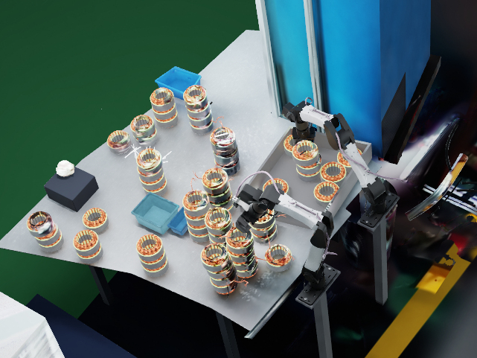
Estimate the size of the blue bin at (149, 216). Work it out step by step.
Actual size: about 16.9 cm
Edge pixels: (138, 203), (170, 220)
Size in the image = sqrt((170 - 138)^2 + (220 - 203)^2) = 36 px
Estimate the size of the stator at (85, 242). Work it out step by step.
Actual size: about 11.1 cm
Edge pixels: (74, 248), (98, 236)
Size in the image = sqrt((98 - 74)^2 + (248 - 236)^2) = 27 px
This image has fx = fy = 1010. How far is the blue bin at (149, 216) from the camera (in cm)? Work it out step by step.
Distance = focal length * actual size / size in the image = 1010 * 16.9 / 36 = 474.1 cm
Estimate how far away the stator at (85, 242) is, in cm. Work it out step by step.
Distance = focal length * actual size / size in the image = 1010 * 11.1 / 27 = 415.2 cm
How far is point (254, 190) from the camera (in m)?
3.82
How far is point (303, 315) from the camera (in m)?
4.90
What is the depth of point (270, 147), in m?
4.66
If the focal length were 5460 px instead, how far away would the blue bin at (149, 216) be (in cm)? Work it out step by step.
Distance = focal length * actual size / size in the image = 5460 * 16.9 / 36 = 2563.2 cm
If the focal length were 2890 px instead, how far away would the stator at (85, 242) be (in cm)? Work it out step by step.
Distance = focal length * actual size / size in the image = 2890 * 11.1 / 27 = 1188.1 cm
